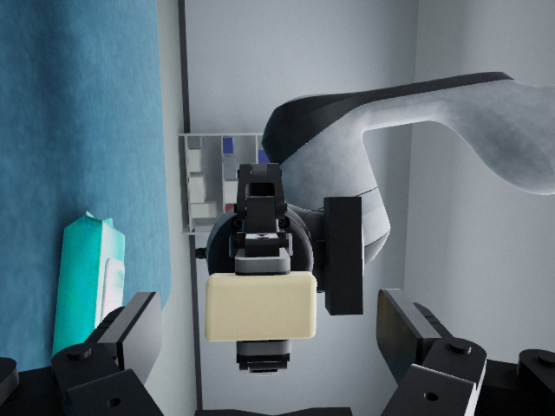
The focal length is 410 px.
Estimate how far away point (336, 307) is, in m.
0.313
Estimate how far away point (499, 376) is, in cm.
9.8
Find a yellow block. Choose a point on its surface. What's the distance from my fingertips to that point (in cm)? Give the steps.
Where the fingertips would meet: pixel (269, 312), depth: about 14.8 cm
Yellow block: pixel (231, 297), depth: about 15.5 cm
Ahead = object depth - fingertip depth = 15.5 - 14.8 = 0.7 cm
Right of the fingertips: about -1.5 cm
Down from the fingertips: about -0.4 cm
Straight-line distance = sqrt(ahead^2 + right^2 + down^2) = sqrt(0.7^2 + (-1.5)^2 + (-0.4)^2) = 1.7 cm
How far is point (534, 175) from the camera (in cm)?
40.1
